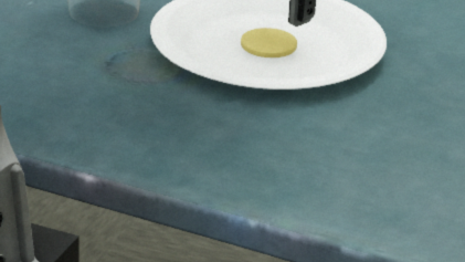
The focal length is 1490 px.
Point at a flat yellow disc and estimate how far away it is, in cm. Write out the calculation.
Position in the image: (260, 46)
Endpoints: (240, 42), (297, 42)
Size in the image = 297 - 240 = 57 px
Actual size ~ 4.9 cm
Depth = focal length * actual size / size in the image = 1490 * 4.9 / 57 = 128.1 cm
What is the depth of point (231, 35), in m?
1.309
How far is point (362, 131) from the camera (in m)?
1.181
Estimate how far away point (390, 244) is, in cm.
104.0
